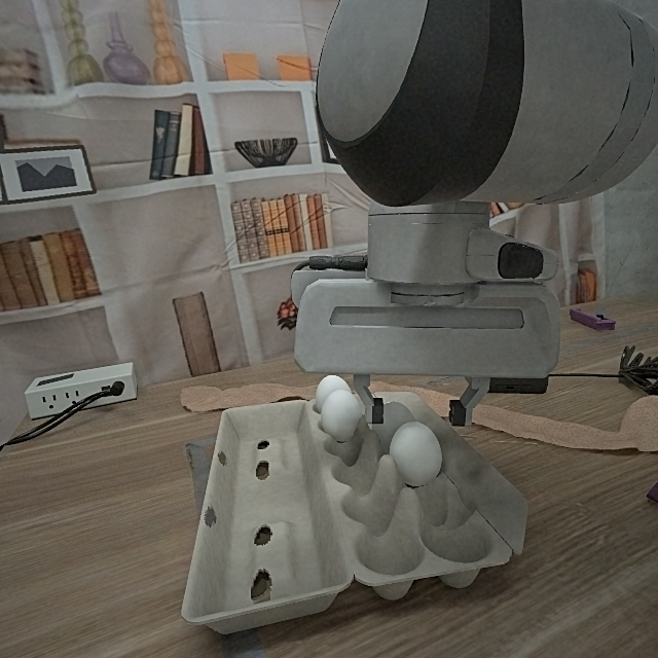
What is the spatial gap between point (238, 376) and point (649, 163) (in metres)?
1.208

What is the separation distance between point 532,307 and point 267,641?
0.914 ft

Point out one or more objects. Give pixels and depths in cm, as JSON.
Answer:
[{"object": "grey egg carton", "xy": [349, 503], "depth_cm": 32.9}, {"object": "coiled black cable", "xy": [640, 372], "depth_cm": 55.7}, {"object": "tan adhesive wrap", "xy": [519, 425], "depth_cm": 47.7}, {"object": "white egg", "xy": [424, 449], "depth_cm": 33.7}]

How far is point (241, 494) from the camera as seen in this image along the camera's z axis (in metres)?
0.389

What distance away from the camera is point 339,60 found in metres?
0.159

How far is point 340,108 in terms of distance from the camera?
16.3cm

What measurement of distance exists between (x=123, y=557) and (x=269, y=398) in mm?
295

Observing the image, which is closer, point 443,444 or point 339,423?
point 443,444

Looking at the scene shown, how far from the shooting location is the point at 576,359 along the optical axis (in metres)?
0.696

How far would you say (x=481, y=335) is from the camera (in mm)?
308

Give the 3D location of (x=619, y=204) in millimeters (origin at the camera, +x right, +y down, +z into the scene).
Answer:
(838, -360, 1189)

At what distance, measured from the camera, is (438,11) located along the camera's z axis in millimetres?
131

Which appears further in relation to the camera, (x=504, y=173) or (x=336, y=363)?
(x=336, y=363)

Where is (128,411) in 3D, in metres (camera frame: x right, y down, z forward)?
(-0.296, 0.122, 0.606)

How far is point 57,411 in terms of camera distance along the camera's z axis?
1.995 ft

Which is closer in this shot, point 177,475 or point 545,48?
point 545,48

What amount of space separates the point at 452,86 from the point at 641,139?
0.122 meters

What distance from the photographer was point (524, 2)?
0.447 ft
